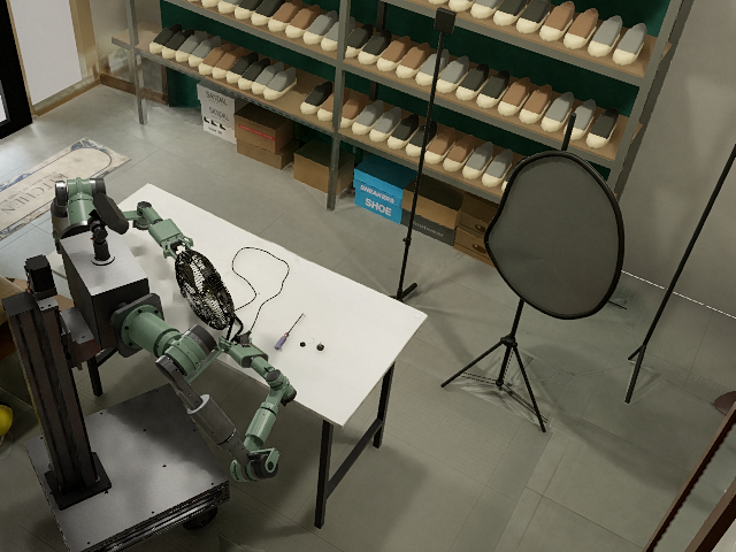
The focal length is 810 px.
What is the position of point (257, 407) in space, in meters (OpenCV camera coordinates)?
(-0.505, 0.599, 3.672)

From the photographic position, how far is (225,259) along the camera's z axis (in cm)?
317.9

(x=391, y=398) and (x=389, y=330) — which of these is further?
(x=391, y=398)

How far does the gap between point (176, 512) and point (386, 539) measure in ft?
2.78

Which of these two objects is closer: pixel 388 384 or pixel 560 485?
pixel 388 384

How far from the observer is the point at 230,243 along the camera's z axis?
3253 millimetres

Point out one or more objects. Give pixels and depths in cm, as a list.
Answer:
- light stand (444,25): 319.4 cm

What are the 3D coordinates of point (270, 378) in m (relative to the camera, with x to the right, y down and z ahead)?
(-0.299, 0.316, 2.480)

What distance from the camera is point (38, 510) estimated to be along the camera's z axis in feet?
10.51

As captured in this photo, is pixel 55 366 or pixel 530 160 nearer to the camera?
pixel 55 366

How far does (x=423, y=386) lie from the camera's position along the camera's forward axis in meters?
3.85

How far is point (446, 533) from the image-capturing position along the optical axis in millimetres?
3288

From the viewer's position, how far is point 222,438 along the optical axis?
86.71 inches

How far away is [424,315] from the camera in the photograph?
3.04 meters

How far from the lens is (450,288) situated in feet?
14.39

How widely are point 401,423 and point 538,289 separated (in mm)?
900

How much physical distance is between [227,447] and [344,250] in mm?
2416

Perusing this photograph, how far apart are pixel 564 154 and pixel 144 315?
5.225ft
